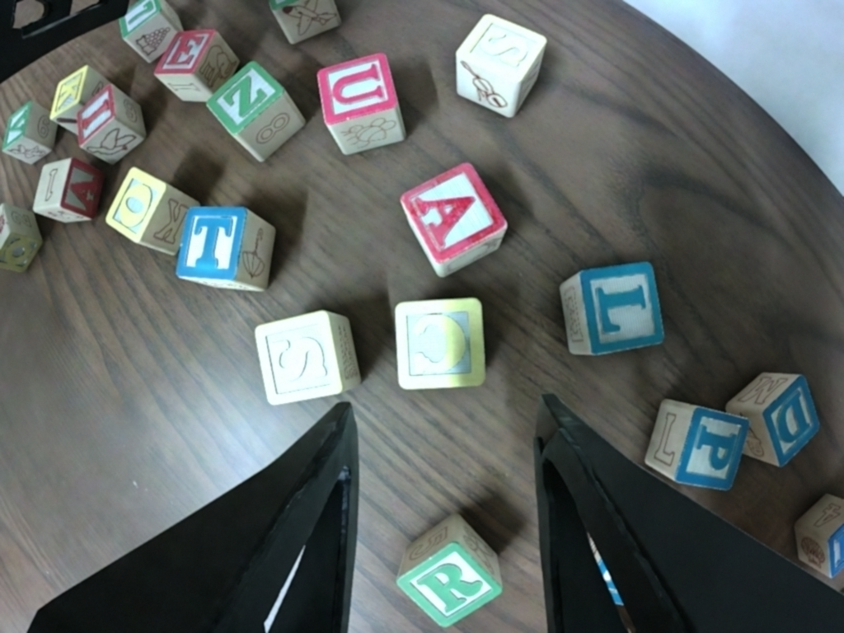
If we only count the gripper's forward direction, how far is the yellow topped block at (446, 332) from the fingertips?
1) 2.0 cm 2) 3.2 cm 3) 8.2 cm 4) 5.1 cm

4)

Quick sanity check: is the letter block at (196, 72) closer than 9.6 cm to the end effector tips?
1) No 2) Yes

1)

How far ahead along the tool axis is the alphabet block at (685, 439) from the TCP? [cm]

2.5 cm

would 10 cm of forward travel leave the gripper short of the spot at pixel (346, 362)
1) Yes 2) No

2)

